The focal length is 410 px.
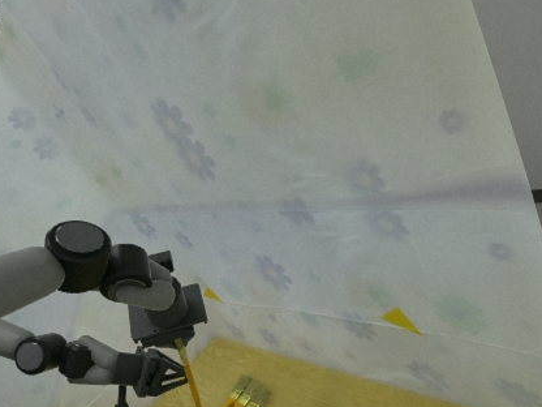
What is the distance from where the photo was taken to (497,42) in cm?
187.2

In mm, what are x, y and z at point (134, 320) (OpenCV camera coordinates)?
(-187, 164, 570)

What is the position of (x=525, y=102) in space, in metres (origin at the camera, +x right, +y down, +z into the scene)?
(1.193, -0.460, 1.926)

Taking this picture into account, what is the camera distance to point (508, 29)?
5.949ft

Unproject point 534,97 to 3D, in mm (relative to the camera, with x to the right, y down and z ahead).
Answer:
(1210, -475, 1887)

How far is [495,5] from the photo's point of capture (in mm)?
1800

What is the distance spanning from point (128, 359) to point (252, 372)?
1.233 feet

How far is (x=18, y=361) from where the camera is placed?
692 mm

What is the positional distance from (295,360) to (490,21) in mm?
1718

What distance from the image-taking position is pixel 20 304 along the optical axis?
402mm

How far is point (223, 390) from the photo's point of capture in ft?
3.307

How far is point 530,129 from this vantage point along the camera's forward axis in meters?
1.977

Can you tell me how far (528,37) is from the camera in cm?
177.9

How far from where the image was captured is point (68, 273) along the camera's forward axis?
441mm
